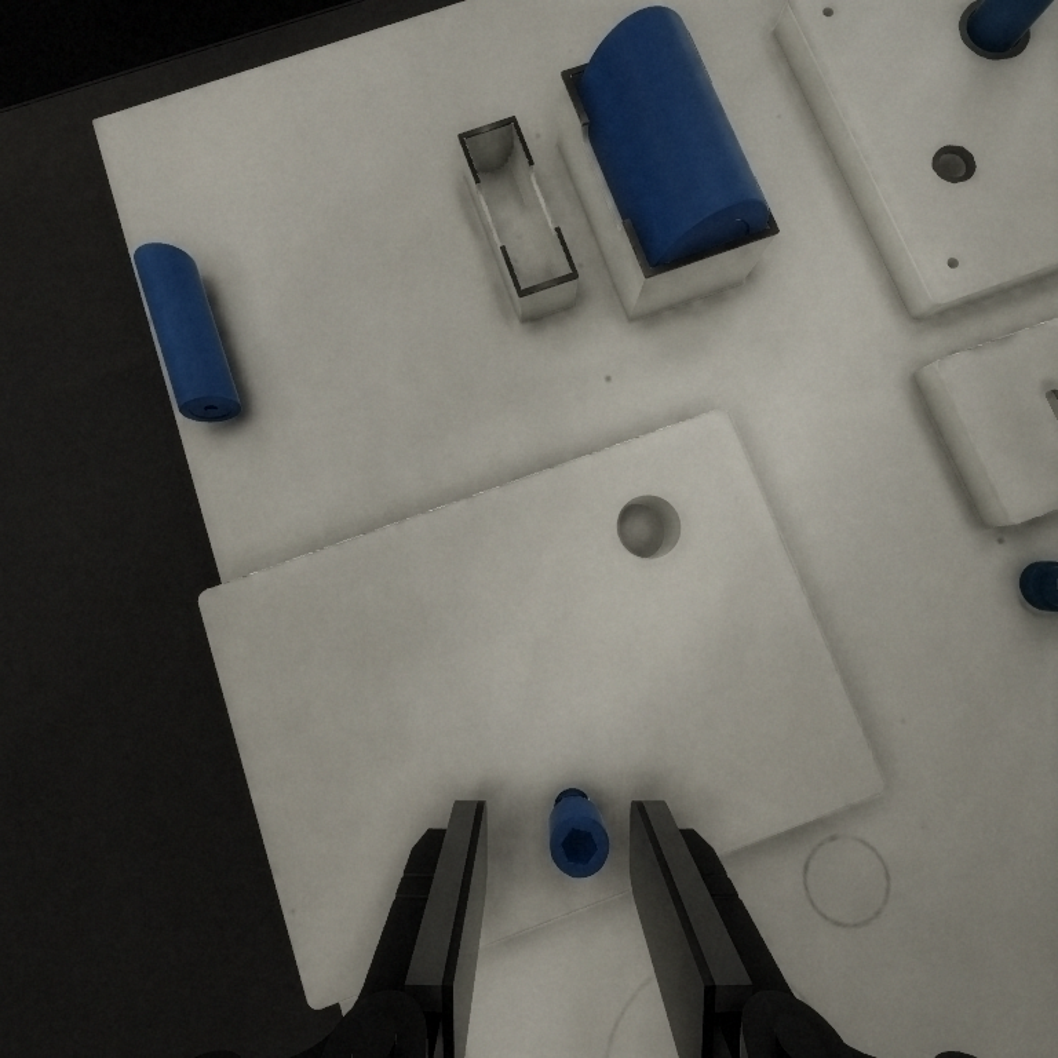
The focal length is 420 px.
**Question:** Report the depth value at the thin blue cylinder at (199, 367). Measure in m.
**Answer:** About 0.116m.

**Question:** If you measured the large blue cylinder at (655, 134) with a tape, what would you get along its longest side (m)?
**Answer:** 0.059m.

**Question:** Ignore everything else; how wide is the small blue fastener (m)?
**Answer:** Somewhere near 0.012m.

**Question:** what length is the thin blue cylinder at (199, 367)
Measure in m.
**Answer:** Somewhere around 0.052m.

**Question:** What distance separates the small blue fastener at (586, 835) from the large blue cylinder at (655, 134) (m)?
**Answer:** They're about 0.168m apart.

